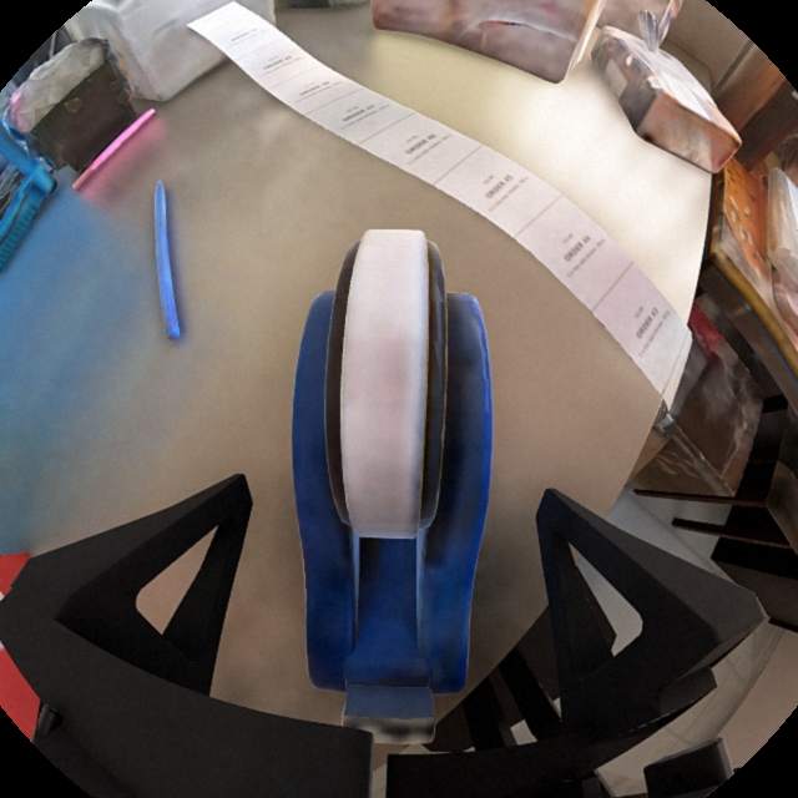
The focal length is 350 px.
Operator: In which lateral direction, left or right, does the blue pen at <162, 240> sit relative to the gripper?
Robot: left
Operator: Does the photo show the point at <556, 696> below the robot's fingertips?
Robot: yes
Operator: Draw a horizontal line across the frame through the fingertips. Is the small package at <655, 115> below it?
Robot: no
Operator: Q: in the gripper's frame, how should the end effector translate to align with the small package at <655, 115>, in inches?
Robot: right: 8.3 / up: 8.4
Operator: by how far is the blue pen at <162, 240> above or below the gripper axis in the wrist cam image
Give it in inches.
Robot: up: 3.5
